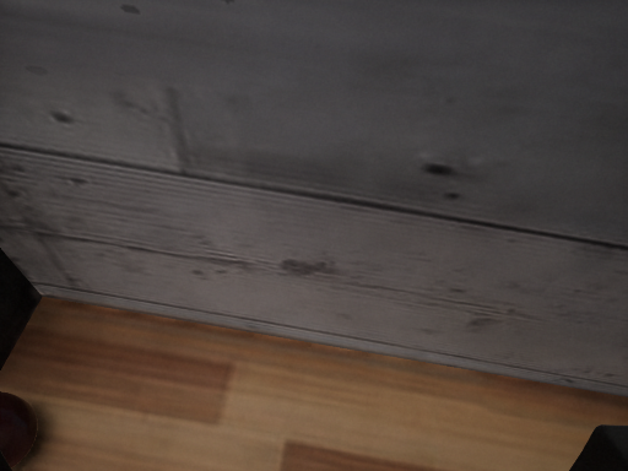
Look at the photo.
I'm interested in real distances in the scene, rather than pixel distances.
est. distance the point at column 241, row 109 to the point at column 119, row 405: 164 millimetres.
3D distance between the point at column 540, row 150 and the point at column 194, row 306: 165 millimetres.
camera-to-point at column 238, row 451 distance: 224 millimetres.
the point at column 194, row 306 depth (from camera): 236 millimetres.
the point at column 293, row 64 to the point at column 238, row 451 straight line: 174 millimetres.
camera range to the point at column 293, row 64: 112 millimetres.
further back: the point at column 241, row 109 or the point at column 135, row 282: The point at column 135, row 282.
